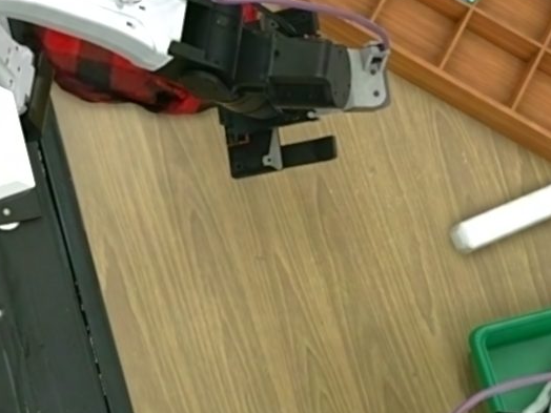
the spot at 95,190 distance from lens (feet): 7
the spot at 151,170 depth (from camera) (feet): 7
the spot at 89,368 camera range (feet): 7
camera-to-spot at 198,195 distance (feet): 7
